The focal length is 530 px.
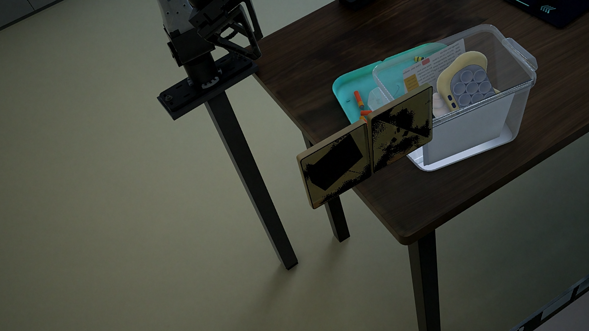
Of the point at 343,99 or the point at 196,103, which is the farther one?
the point at 196,103

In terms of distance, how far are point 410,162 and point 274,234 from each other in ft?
2.32

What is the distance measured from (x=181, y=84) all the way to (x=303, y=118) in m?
0.29

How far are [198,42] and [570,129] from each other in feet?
2.19

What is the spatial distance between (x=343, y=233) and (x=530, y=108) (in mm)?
858

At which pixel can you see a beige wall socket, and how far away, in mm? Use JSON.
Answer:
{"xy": [339, 163], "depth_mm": 581}

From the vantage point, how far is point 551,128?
2.836 ft

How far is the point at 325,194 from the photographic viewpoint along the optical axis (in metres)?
0.62

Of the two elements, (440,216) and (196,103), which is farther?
(196,103)

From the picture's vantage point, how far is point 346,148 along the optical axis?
58.5cm

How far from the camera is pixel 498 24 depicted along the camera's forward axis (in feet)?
3.48

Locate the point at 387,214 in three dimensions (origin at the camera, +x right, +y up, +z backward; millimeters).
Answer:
(144, -77, -828)

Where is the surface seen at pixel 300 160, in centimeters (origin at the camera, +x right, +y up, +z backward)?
(0.6, 0.5, -54.7)

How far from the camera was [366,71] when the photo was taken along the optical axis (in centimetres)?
104.3

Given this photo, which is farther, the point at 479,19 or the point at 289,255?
the point at 289,255

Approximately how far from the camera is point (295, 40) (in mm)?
1181

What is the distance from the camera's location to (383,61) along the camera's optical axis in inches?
41.01

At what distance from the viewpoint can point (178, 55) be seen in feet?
3.34
